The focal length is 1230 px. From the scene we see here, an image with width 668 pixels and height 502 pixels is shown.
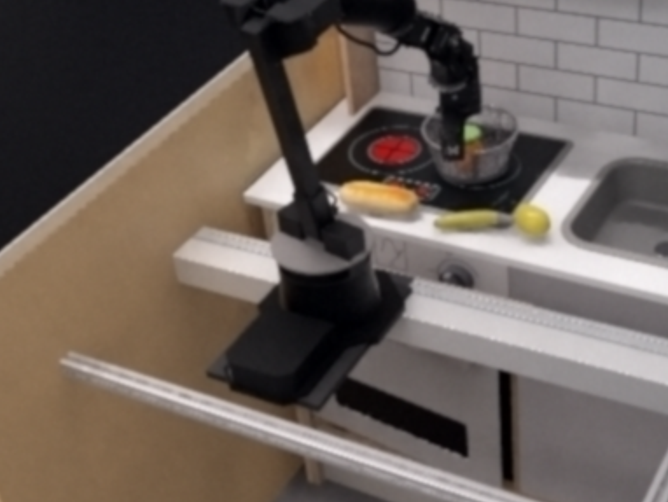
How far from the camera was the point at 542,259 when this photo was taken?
1405mm

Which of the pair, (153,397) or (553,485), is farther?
(553,485)

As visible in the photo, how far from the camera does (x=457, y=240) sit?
57.25 inches

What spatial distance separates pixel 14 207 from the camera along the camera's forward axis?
178.6 centimetres

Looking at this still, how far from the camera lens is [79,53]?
6.043 ft

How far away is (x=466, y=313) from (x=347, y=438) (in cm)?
51.9

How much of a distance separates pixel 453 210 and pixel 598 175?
187mm

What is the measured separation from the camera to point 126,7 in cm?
191.6

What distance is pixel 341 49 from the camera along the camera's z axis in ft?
5.468

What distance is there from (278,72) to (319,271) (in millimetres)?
218

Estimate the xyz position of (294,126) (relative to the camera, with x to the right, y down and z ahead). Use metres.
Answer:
(-0.038, -0.120, 1.197)

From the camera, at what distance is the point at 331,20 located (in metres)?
1.126

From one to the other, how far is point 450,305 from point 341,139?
40.2 cm

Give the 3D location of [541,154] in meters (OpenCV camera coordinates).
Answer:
(0.264, -0.122, 1.583)

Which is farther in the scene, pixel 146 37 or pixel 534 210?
pixel 146 37

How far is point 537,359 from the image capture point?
1278mm

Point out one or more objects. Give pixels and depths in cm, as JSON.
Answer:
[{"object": "grey mesh container", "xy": [481, 174], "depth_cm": 153.0}]

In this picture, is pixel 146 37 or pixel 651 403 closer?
pixel 651 403
